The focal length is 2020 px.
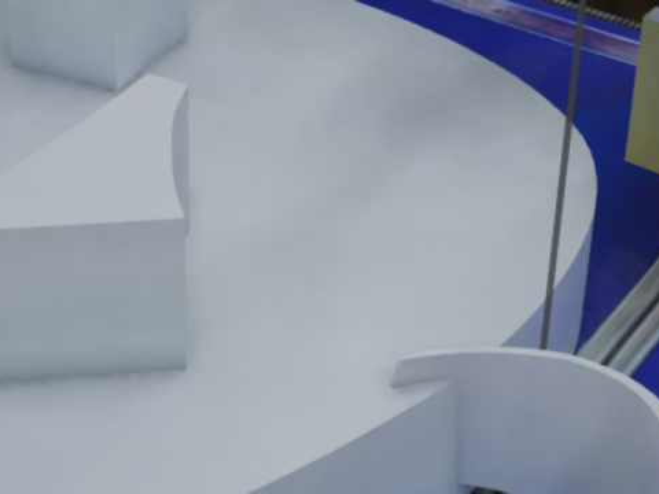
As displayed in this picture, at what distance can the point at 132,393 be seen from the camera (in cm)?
118.5

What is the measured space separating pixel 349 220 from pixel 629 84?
1.498 ft

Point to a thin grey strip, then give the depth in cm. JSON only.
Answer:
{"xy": [559, 190], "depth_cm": 120.0}

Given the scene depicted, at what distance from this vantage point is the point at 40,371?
1.19 meters

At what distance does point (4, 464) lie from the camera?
113.2 cm

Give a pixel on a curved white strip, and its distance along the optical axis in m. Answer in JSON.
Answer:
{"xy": [611, 450], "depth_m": 1.223}

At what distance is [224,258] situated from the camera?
1.30 metres

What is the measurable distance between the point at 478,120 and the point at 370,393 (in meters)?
0.32

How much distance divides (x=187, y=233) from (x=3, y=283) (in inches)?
7.77

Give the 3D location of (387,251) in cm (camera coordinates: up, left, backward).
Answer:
(-0.3, -3.8, -131.1)

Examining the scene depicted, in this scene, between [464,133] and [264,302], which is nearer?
[264,302]

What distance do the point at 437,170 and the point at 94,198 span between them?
31.8 cm

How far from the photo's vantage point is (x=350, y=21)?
1557 millimetres

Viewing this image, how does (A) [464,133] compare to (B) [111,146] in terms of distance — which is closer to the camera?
(B) [111,146]

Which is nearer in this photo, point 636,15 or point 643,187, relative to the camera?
point 643,187

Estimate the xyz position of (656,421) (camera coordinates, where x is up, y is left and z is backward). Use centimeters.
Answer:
(-10.2, -19.2, -118.0)

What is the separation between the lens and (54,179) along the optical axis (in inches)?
45.97

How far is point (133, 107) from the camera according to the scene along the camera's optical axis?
123.4cm

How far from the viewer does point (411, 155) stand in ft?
4.61
